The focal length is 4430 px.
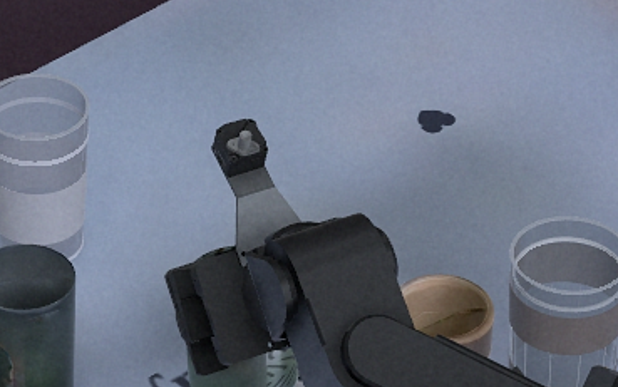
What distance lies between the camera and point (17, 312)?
2899mm

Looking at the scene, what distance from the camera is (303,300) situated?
101.20 inches

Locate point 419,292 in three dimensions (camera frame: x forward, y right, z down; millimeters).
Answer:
(2926, 73, 65)

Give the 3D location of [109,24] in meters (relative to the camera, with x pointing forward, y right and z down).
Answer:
(3.658, -0.165, -0.140)

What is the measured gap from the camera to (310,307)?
2567 mm

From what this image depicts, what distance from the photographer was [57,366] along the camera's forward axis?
2942 millimetres

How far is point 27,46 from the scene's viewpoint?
3758mm

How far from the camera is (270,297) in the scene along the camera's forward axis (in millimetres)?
2597

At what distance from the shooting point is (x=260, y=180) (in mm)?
2684

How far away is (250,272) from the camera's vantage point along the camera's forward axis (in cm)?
261.8
